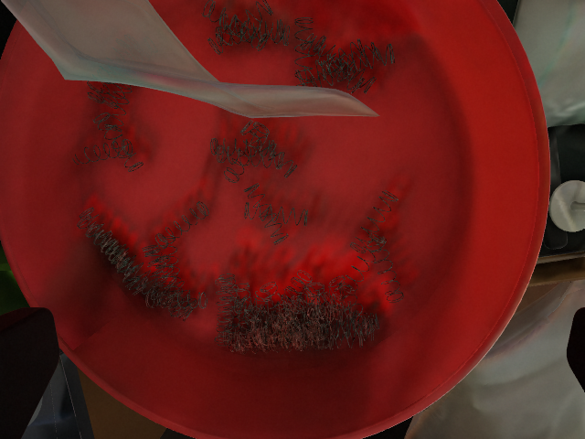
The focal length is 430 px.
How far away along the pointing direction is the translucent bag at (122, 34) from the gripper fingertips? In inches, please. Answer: roughly 2.7 in
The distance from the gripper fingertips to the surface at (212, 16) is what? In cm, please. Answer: roughly 17.3 cm
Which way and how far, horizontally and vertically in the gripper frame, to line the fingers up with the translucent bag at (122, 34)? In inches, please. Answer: left by 2.0 in; up by 2.1 in
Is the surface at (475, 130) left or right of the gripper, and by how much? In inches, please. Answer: right by 2.8 in
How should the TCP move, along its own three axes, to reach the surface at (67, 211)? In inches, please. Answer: left by 4.6 in; down by 0.8 in; forward by 5.7 in
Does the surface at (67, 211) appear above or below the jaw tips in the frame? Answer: above
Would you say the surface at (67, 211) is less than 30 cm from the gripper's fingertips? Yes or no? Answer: yes
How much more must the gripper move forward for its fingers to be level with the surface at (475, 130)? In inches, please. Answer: roughly 4.6 in
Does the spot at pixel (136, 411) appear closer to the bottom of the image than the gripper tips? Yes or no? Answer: yes
